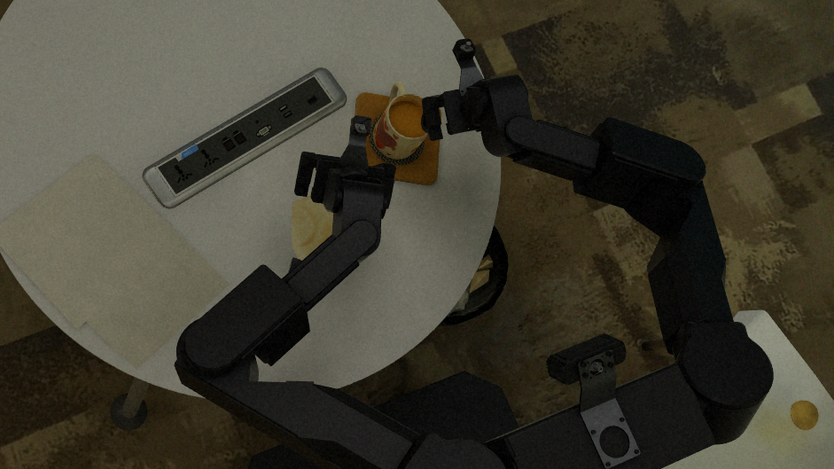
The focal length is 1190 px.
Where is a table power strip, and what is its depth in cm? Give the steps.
Position in the image: (193, 176)
Opposite edges: (151, 192), (337, 81)
Size in pixels = sqrt((337 - 151)^2 + (192 - 81)^2) = 217 px
Real size ≈ 38.1 cm
Distance = focal length * real size / size in pixels = 1190 * 38.1 / 217 = 208.9 cm
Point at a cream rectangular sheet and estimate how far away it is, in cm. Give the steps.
Position in the image: (128, 286)
Opposite edges: (48, 195), (182, 327)
Size in pixels = sqrt((182 - 48)^2 + (327 - 195)^2) = 188 px
Real size ≈ 30.1 cm
Distance = focal length * real size / size in pixels = 1190 * 30.1 / 188 = 190.5 cm
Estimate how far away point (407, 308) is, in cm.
196.9
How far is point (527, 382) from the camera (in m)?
2.754
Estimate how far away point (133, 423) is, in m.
2.542
